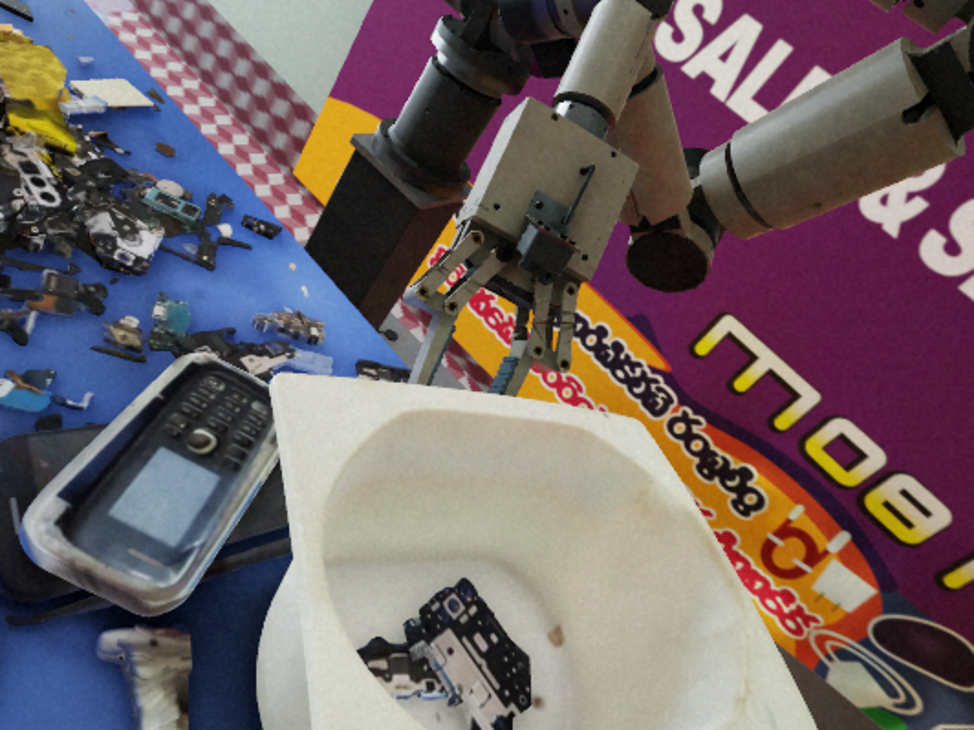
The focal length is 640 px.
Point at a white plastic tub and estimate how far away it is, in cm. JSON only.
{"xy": [603, 622], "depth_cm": 32.0}
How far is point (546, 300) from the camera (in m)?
0.371
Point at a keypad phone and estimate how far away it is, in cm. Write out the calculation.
Position in the image: (163, 458)
Edge pixels: (84, 588), (232, 364)
Size in the image = √((232 − 84)² + (588 − 364)²) = 268 px
True size ≈ 11.9 cm
Distance = focal length × true size ÷ size in the image = 640 × 11.9 ÷ 268 = 28.4 cm
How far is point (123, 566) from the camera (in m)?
0.232
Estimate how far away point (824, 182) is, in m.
0.496
